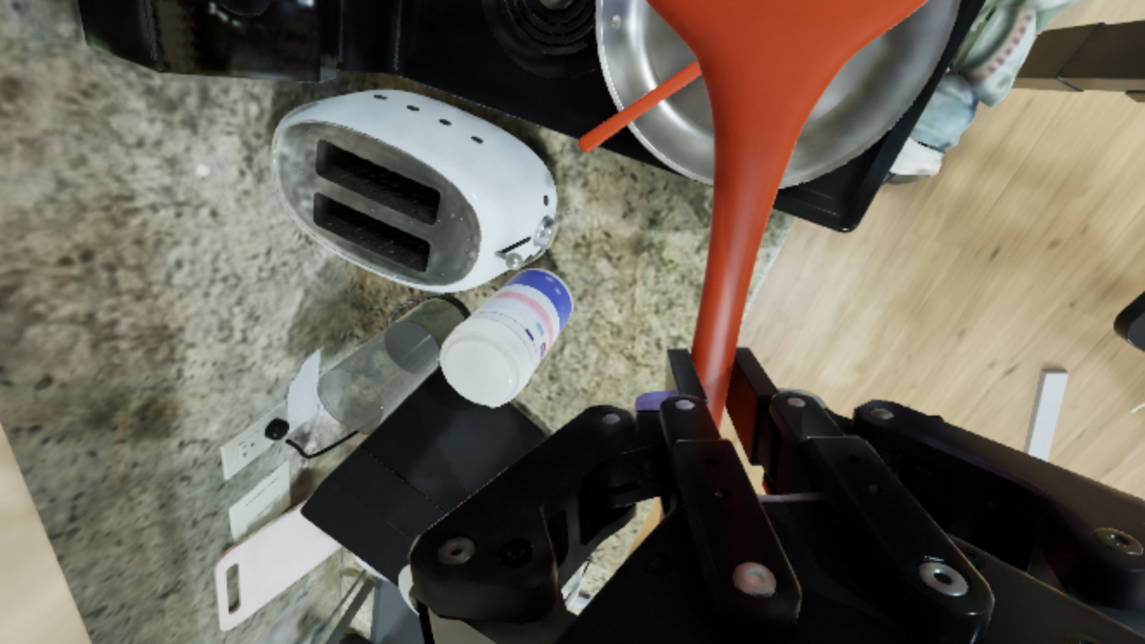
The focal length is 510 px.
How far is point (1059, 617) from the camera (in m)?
0.071
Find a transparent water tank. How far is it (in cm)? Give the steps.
Position in the image: (411, 343)
Opposite edges: (331, 417), (458, 299)
Span in the image = √((458 − 331)² + (417 − 299)²) = 173 px
Real span ≈ 24.5 cm
Depth = focal length × real span / span in the image = 510 × 24.5 / 173 = 72.2 cm
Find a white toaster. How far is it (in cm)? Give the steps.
Position in the image: (371, 175)
Opposite edges: (377, 273), (448, 105)
Span in the image = √((448 − 377)² + (273 − 105)²) = 182 px
Real span ≈ 22.2 cm
Depth = focal length × real span / span in the image = 510 × 22.2 / 182 = 62.2 cm
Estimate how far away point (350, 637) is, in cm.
132.9
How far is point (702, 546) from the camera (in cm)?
7.7
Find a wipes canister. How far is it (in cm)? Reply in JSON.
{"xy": [496, 345], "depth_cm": 56.6}
